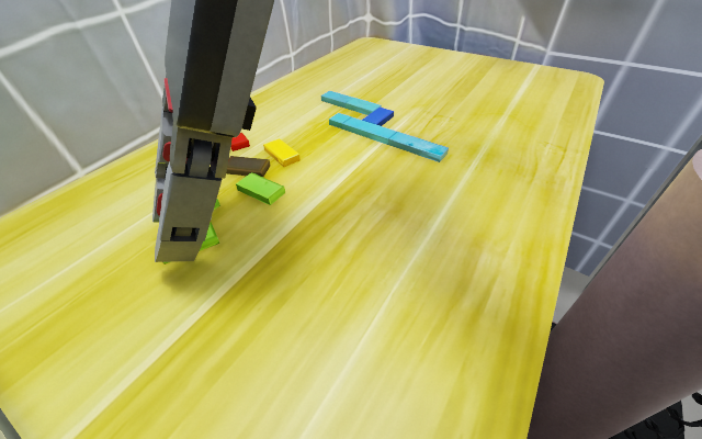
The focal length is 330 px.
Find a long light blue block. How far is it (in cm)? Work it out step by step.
Location: (395, 139)
Endpoints: (390, 137), (446, 155)
Span in the image = √((446 − 390)² + (155 − 137)²) = 59 px
Actual span ≈ 9.0 cm
Depth = focal length × actual span / span in the image = 330 × 9.0 / 59 = 50.3 cm
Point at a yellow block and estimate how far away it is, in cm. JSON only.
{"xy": [284, 153], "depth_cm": 48.7}
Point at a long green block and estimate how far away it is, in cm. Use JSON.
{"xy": [264, 191], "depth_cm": 42.2}
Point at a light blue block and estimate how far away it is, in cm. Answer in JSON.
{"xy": [342, 99], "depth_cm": 62.0}
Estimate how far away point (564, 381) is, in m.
0.500
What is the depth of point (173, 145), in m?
0.241
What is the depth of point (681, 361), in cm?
35.7
